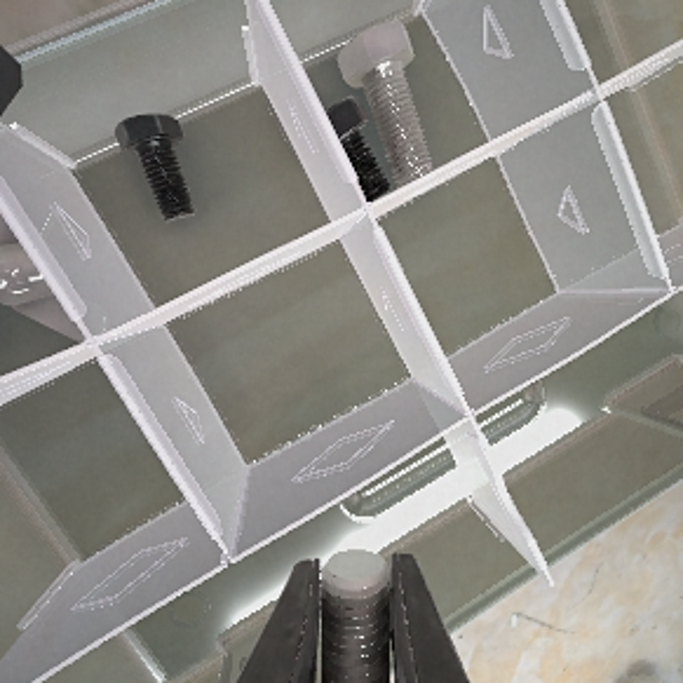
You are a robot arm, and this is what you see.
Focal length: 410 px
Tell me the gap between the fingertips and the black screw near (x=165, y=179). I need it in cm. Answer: 13.2
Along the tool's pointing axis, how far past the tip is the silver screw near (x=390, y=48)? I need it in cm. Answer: 9.4
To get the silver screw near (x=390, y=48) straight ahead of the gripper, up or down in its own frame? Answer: up
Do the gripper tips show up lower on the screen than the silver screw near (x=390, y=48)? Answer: yes
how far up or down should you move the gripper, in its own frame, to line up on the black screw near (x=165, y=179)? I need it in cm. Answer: 8.6 up
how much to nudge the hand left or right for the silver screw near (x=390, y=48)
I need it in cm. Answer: 1.0 to the right
